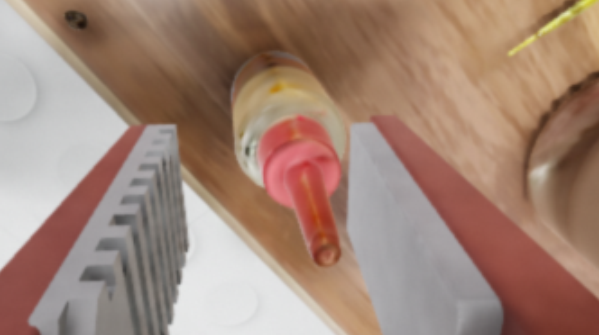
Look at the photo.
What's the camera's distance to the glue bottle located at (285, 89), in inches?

About 6.5in from the camera.

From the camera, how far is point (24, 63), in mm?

The camera is 628mm from point (24, 63).

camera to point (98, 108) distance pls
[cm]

Roughly 66.9cm.

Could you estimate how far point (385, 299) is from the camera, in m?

Around 0.055m.

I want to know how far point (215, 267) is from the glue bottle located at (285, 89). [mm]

Around 685mm.

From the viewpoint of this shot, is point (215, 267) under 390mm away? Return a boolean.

false

